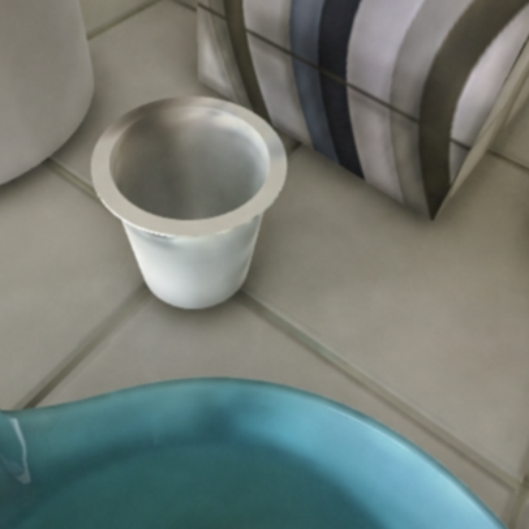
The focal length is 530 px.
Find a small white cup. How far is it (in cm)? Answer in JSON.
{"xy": [193, 151], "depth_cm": 15.1}
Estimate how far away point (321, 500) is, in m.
0.090
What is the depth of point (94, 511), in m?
0.088
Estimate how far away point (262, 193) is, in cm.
12.3
